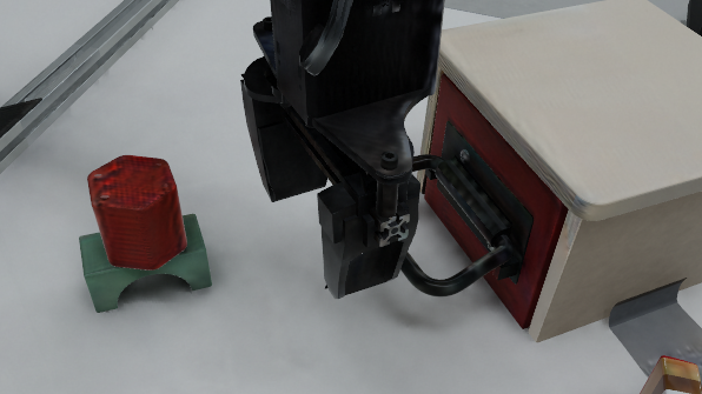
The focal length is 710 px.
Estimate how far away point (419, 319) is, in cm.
37.9
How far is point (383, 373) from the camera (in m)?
0.354
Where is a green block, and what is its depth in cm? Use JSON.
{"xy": [101, 276], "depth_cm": 35.2}
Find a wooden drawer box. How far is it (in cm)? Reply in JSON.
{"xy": [614, 129], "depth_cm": 32.8}
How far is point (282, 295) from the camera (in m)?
0.385
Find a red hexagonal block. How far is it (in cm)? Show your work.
Location: (136, 219)
Opposite edges: (122, 155), (156, 269)
Size in pixels = sqrt((156 - 122)**2 + (269 - 155)**2) = 119 px
True size ~ 5.8 cm
Distance = focal length * true size / size in pixels = 710 * 5.8 / 119 = 34.6 cm
